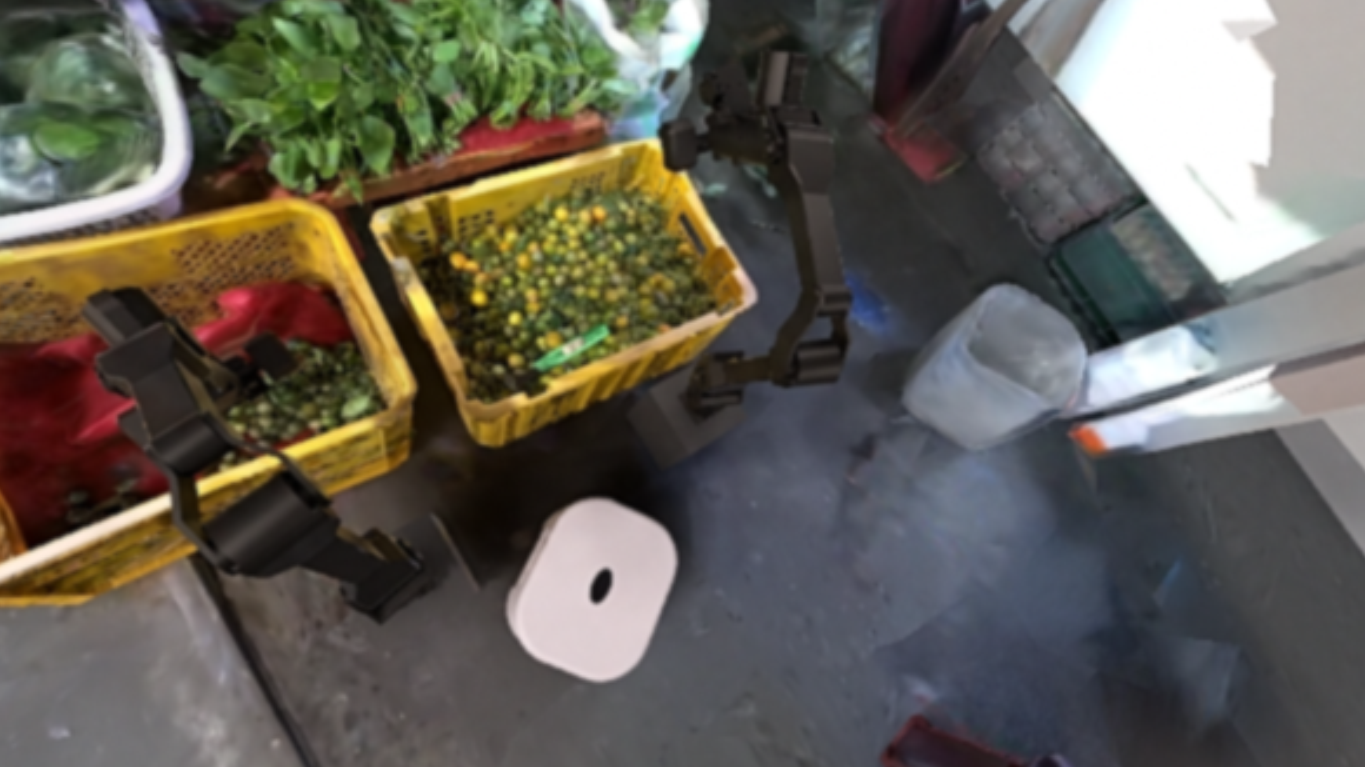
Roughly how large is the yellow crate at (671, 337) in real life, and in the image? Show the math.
Real size ≈ 52.9 cm
Opposite edges: (421, 337), (703, 209)
Apparent size = sqrt((703 - 421)^2 + (337 - 209)^2) = 310 px
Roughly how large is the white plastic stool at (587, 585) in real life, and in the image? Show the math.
Real size ≈ 24.9 cm
Opposite edges: (529, 556), (658, 620)
Apparent size = sqrt((658 - 529)^2 + (620 - 556)^2) = 144 px
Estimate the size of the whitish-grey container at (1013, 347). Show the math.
Real size ≈ 30.4 cm
Opposite edges: (947, 324), (1046, 423)
Apparent size = sqrt((1046 - 947)^2 + (423 - 324)^2) = 140 px
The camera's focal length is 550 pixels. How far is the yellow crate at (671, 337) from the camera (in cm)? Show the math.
Distance from the camera = focal length * real size / apparent size = 550 * 52.9 / 310 = 93.9 cm
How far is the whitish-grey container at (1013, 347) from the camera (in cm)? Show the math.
Distance from the camera = focal length * real size / apparent size = 550 * 30.4 / 140 = 119.4 cm
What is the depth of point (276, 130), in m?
0.71
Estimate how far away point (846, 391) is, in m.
1.35
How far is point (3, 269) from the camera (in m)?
0.63
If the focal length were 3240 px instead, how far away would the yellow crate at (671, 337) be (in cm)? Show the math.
Distance from the camera = focal length * real size / apparent size = 3240 * 52.9 / 310 = 552.9 cm
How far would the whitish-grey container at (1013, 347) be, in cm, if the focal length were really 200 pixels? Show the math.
Distance from the camera = focal length * real size / apparent size = 200 * 30.4 / 140 = 43.4 cm
